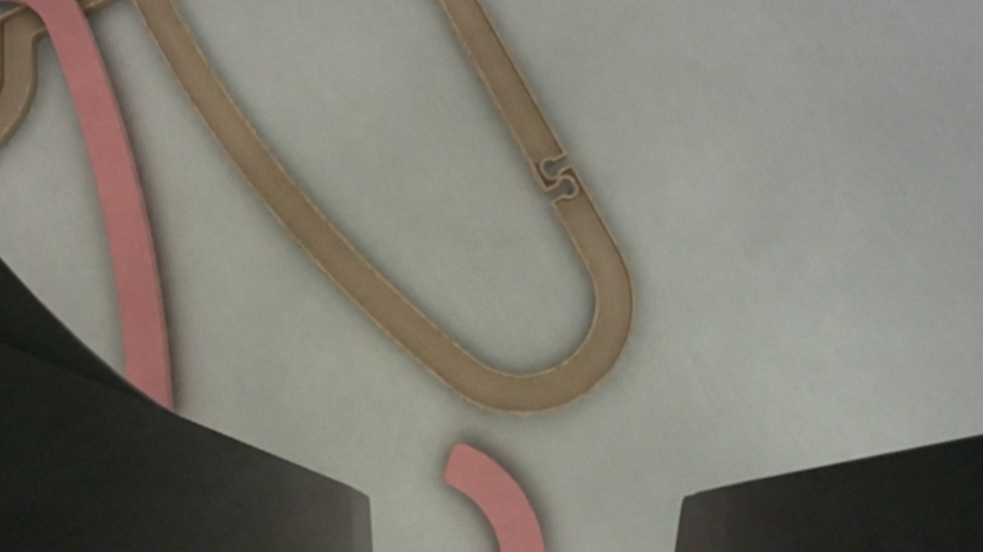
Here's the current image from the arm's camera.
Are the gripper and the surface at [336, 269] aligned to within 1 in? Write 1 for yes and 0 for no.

0

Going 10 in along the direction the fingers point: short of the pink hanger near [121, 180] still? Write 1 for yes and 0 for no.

0

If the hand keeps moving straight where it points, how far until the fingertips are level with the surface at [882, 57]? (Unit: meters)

0.224 m

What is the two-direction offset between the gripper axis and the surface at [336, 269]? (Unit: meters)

0.049 m to the left, then 0.051 m down

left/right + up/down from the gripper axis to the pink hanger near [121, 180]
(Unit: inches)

4.9 in to the left, then 1.0 in down

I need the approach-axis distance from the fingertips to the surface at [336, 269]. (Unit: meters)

0.189 m

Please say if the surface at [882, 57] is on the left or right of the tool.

right

